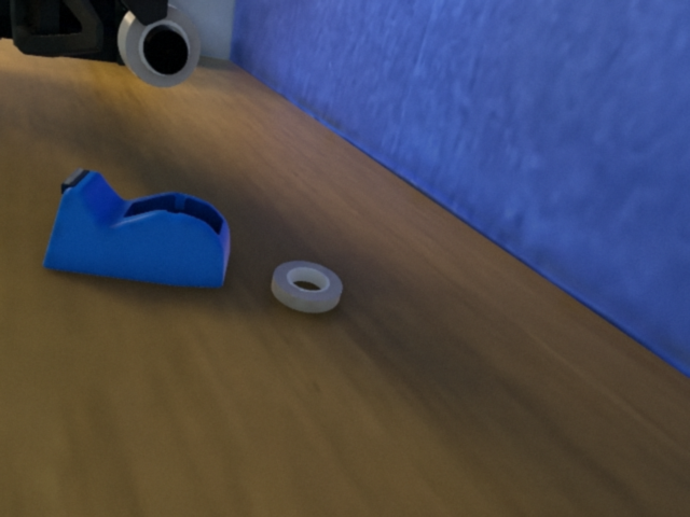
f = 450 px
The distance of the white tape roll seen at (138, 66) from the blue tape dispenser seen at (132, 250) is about 10.7 cm.
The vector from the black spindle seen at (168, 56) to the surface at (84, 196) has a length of 9.5 cm.
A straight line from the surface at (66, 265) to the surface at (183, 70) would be 13.7 cm long.
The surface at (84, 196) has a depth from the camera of 26.6 cm.
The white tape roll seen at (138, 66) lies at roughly 25.5 cm from the camera.
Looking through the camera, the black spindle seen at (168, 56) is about 25.6 cm away.
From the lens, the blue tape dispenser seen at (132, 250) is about 27.6 cm away.
